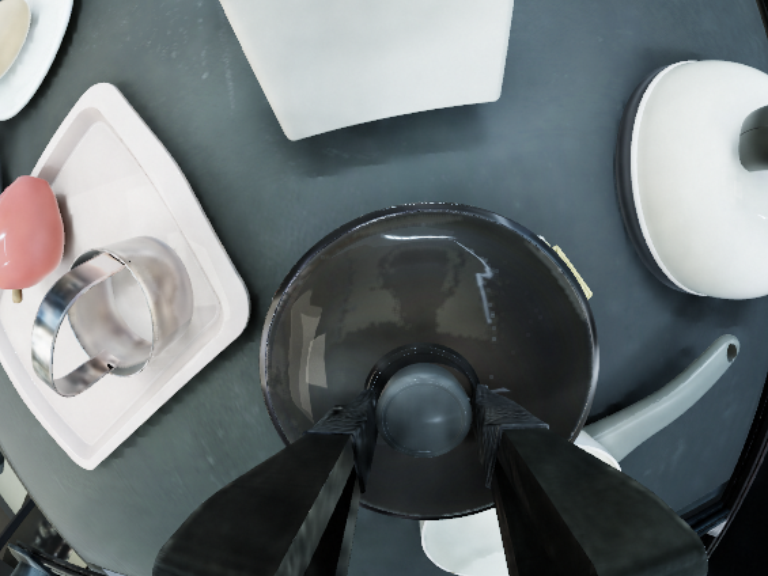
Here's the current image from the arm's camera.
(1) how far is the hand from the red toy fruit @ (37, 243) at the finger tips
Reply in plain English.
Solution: The Euclidean distance from the gripper fingertips to the red toy fruit @ (37, 243) is 183 millimeters.
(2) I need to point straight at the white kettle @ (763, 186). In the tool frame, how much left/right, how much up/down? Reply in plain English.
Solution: To center the white kettle @ (763, 186) on the tool axis, the gripper moves 122 millimeters right and 76 millimeters up.
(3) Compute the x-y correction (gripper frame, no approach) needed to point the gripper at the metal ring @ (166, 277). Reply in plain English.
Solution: To line the gripper up with the metal ring @ (166, 277) in its own frame, it should move 105 millimeters left and 27 millimeters up.
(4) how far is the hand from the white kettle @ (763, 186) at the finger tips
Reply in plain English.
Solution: The Euclidean distance from the gripper fingertips to the white kettle @ (763, 186) is 144 millimeters.
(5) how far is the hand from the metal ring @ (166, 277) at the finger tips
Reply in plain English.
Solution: The Euclidean distance from the gripper fingertips to the metal ring @ (166, 277) is 113 millimeters.
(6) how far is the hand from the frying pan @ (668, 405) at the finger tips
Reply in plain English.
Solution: The Euclidean distance from the gripper fingertips to the frying pan @ (668, 405) is 129 millimeters.
